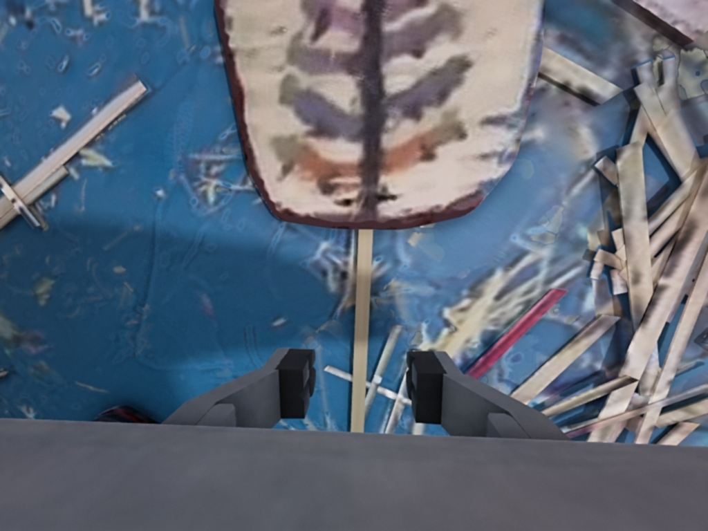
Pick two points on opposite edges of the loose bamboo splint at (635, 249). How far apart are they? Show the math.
Physical span ≈ 9.9 cm
Edges: (627, 144), (641, 319)
Apparent span = √((641 − 627)² + (319 − 144)²) = 176 px
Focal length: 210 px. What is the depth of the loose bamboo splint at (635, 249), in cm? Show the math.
Distance from the camera = focal length × physical span / apparent span = 210 × 9.9 / 176 = 11.8 cm
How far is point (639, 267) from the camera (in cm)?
12.2
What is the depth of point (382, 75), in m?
0.117
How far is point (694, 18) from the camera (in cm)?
10.9
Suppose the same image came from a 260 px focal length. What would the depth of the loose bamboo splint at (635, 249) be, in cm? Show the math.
Distance from the camera = focal length × physical span / apparent span = 260 × 9.9 / 176 = 14.6 cm
